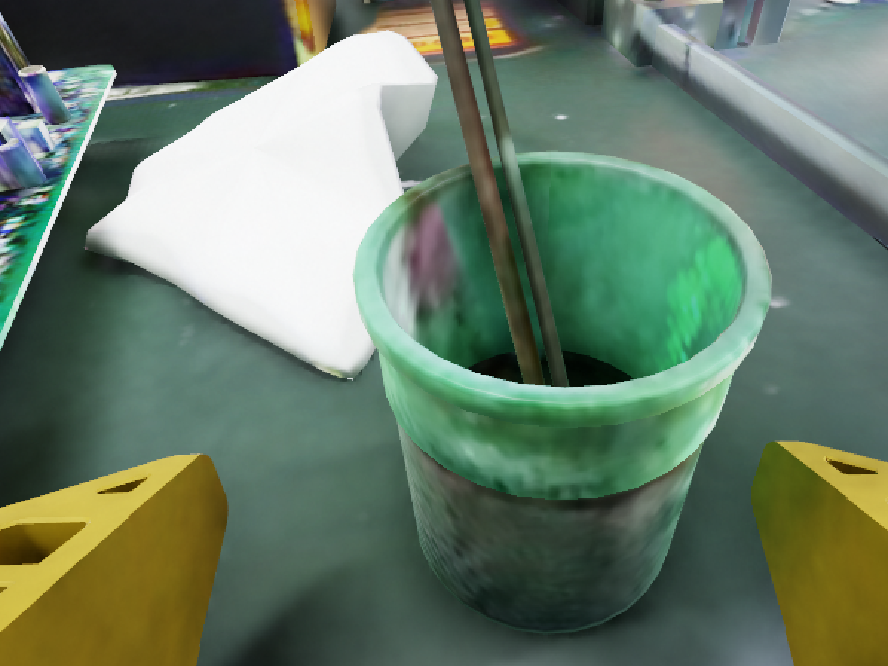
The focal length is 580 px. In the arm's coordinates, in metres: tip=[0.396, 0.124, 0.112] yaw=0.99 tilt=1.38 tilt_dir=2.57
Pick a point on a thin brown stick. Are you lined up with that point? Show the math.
Thin brown stick: at (450, 23)
Where the gripper would land if lowered vertically: (493, 512)
Gap right in the image ≈ -0.004 m
Gap up in the image ≈ 0.046 m
Image right, in the arm's axes = (cos(yaw), sin(yaw)) = (cos(0.99), sin(0.99)) = (0.549, 0.836)
Image up, in the arm's axes = (-sin(yaw), cos(yaw)) = (-0.836, 0.549)
Move = gap right × image right + gap up × image up = -0.004 × (0.549, 0.836) + 0.046 × (-0.836, 0.549) = (-0.041, 0.022) m
Goal = tip + move = (0.396, 0.124) + (-0.041, 0.022) = (0.355, 0.146) m
Distance to move = √((-0.041)² + 0.022²) = 0.047 m
Lined up (within 0.02 m)? 0.047 ≥ 0.02, so no
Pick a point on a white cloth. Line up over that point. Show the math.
White cloth: at (306, 164)
Where the gripper would land if lowered vertically: (493, 512)
Gap right in the image ≈ -0.061 m
Gap up in the image ≈ 0.130 m
Image right, in the arm's axes = (cos(yaw), sin(yaw)) = (cos(0.99), sin(0.99)) = (0.549, 0.836)
Image up, in the arm's axes = (-sin(yaw), cos(yaw)) = (-0.836, 0.549)
Move = gap right × image right + gap up × image up = -0.061 × (0.549, 0.836) + 0.130 × (-0.836, 0.549) = (-0.142, 0.020) m
Goal = tip + move = (0.396, 0.124) + (-0.142, 0.020) = (0.254, 0.144) m
Distance to move = √((-0.142)² + 0.020²) = 0.143 m
Lined up before the move (within 0.02 m)? 0.143 ≥ 0.02, so no
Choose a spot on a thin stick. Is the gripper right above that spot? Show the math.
Thin stick: at (510, 152)
Where the gripper would land if lowered vertically: (493, 512)
Gap right in the image ≈ 0.005 m
Gap up in the image ≈ 0.036 m
Image right, in the arm's axes = (cos(yaw), sin(yaw)) = (cos(0.99), sin(0.99)) = (0.549, 0.836)
Image up, in the arm's axes = (-sin(yaw), cos(yaw)) = (-0.836, 0.549)
Move = gap right × image right + gap up × image up = 0.005 × (0.549, 0.836) + 0.036 × (-0.836, 0.549) = (-0.027, 0.024) m
Goal = tip + move = (0.396, 0.124) + (-0.027, 0.024) = (0.369, 0.148) m
Distance to move = √((-0.027)² + 0.024²) = 0.036 m
Lined up (within 0.02 m)? 0.036 ≥ 0.02, so no
